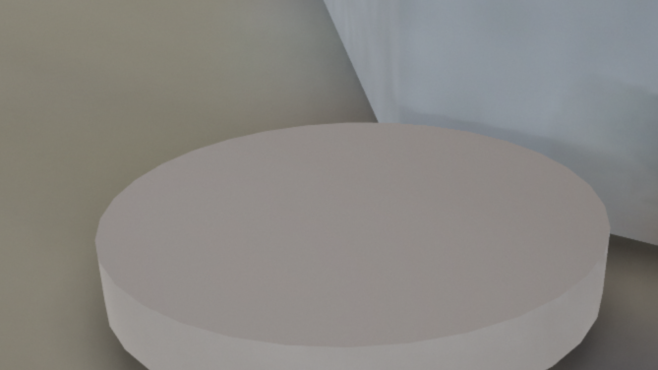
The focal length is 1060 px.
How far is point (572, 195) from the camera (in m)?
0.152
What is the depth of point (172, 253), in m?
0.143
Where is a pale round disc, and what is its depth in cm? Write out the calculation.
Position in the image: (387, 264)
Opposite edges: (100, 276), (604, 276)
Size in the image = 604 − 100 = 504 px
Physical size ≈ 6.5 cm
Depth = focal length × physical size ÷ size in the image = 1060 × 6.5 ÷ 504 = 13.7 cm
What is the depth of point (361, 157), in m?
0.168
